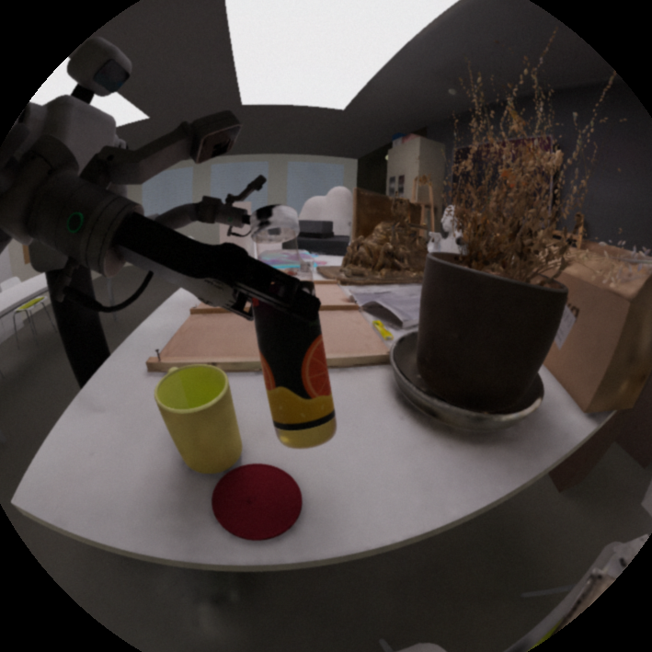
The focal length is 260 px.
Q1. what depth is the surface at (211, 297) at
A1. Approximately 18.3 centimetres.

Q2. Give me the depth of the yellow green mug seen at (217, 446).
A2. That's 22.1 centimetres.

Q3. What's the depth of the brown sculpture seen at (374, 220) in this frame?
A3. Its depth is about 108.7 centimetres.

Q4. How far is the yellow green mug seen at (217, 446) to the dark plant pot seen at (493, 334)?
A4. About 31.7 centimetres, straight-line.

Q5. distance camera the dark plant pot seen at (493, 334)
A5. It's about 25.6 centimetres away.

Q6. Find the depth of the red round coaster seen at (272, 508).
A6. About 20.2 centimetres from the camera.

